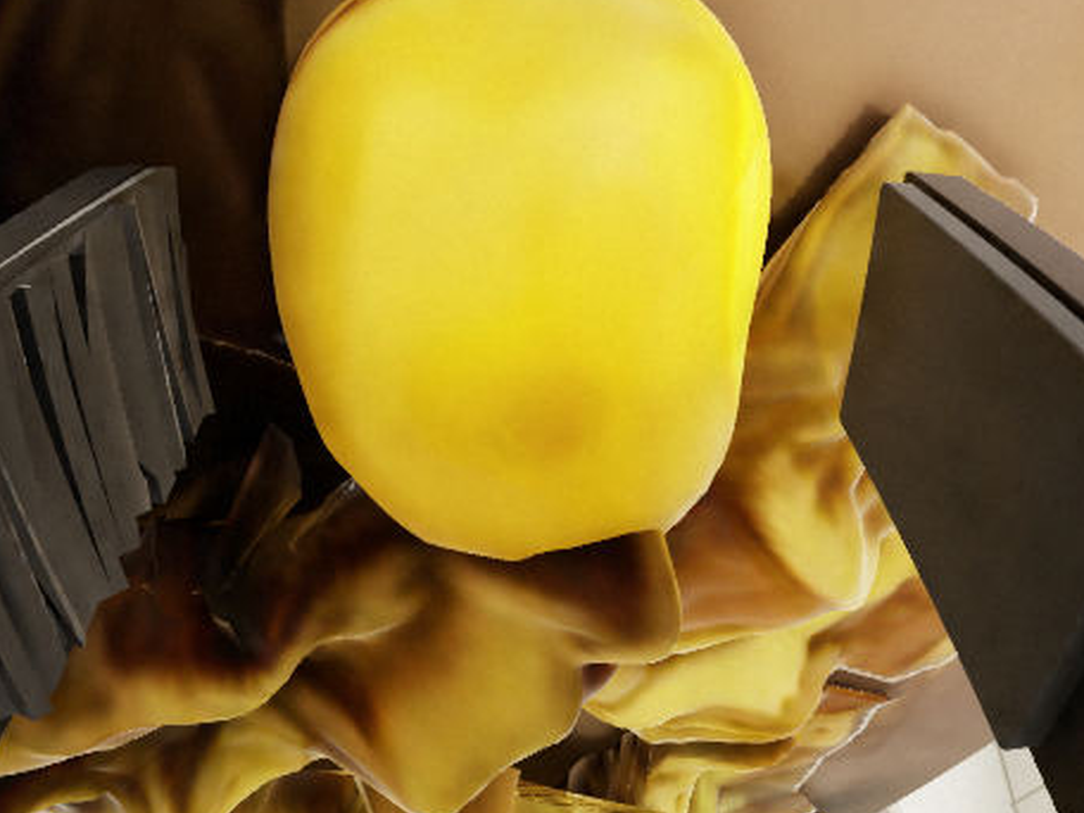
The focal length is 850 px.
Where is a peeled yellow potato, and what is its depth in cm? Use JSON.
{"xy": [550, 219], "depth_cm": 6.8}
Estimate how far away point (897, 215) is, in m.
0.072
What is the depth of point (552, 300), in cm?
7.1
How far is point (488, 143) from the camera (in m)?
0.067
